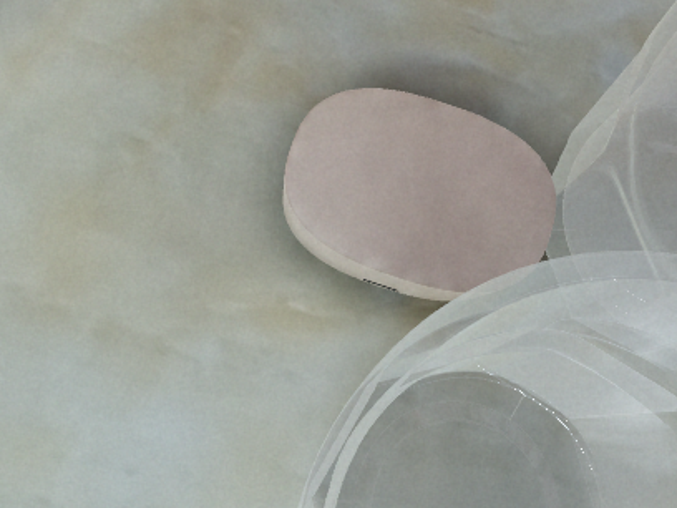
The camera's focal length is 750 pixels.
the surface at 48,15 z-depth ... 18 centimeters
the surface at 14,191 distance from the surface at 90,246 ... 2 centimeters
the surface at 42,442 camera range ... 16 centimeters
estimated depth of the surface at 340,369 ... 17 centimeters
